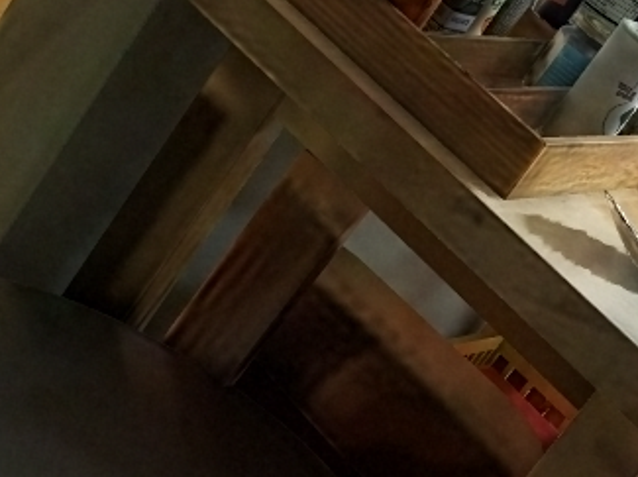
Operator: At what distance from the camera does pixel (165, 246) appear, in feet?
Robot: 5.3
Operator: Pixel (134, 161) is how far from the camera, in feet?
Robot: 5.4
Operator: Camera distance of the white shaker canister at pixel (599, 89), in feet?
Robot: 5.0
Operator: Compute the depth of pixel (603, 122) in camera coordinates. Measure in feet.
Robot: 5.0
